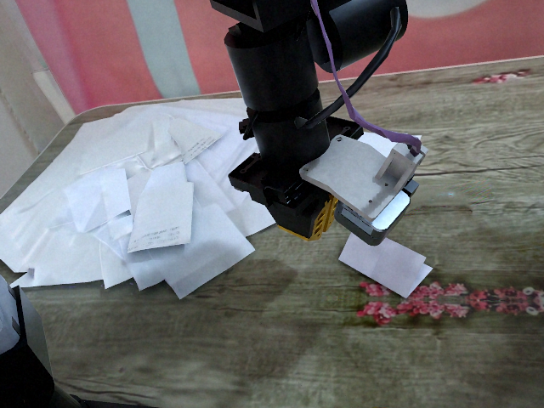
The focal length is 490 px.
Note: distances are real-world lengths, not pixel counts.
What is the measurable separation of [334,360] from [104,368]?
22.7 centimetres

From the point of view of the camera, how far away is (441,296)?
1.407ft

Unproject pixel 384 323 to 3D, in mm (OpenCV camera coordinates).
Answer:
(98, 104, 425)

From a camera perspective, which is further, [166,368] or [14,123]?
[14,123]

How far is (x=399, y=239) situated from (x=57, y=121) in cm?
98.5

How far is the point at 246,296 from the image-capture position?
0.491 m

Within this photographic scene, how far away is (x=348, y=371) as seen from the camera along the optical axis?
0.403 metres

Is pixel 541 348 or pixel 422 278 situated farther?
pixel 422 278

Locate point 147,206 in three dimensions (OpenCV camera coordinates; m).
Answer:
(-0.151, 0.003, 0.591)

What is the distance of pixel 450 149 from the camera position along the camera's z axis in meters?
0.565

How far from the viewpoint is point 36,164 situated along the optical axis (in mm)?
830

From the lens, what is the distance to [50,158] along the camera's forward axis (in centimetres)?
83.2

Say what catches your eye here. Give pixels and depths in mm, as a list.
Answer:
- white paper sheet (189, 133): 686 mm

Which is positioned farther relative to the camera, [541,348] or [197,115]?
[197,115]

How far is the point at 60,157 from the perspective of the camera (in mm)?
799

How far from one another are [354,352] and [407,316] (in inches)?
2.22

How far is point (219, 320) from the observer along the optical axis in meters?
0.478

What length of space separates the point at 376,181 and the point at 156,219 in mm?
304
